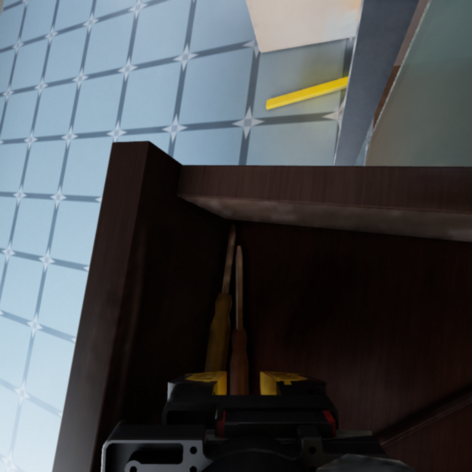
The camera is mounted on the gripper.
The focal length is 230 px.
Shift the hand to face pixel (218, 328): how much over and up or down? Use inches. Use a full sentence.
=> Depth aside, aligning with pixel (218, 328) needs a move of 0.8 inches to the left and 1.3 inches up.
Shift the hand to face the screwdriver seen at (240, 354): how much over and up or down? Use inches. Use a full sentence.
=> Depth aside, aligning with the screwdriver seen at (240, 354) needs a move of 0.1 inches to the left and 0.5 inches up.
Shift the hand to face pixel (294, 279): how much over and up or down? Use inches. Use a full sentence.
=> Depth aside, aligning with pixel (294, 279) needs a move of 1.7 inches to the right and 2.9 inches up.
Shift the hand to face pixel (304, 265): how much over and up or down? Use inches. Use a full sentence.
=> Depth aside, aligning with pixel (304, 265) needs a move of 2.0 inches to the right and 3.4 inches up.
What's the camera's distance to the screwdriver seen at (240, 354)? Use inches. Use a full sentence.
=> In camera coordinates, the screwdriver seen at (240, 354) has a depth of 7.4 inches.
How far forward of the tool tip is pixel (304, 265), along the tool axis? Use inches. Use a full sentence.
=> The approach-axis offset between the TCP and pixel (304, 265) is 0.4 inches.
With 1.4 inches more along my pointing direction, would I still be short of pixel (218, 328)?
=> no
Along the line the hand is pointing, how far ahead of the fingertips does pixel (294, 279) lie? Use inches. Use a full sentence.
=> The approach-axis offset between the TCP and pixel (294, 279) is 0.5 inches.
